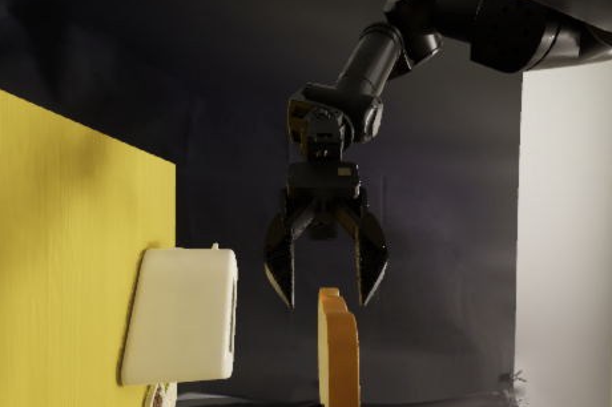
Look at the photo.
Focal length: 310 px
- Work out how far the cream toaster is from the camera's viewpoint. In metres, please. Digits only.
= 0.500
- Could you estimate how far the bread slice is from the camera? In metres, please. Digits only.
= 0.155
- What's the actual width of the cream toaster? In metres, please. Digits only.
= 0.191
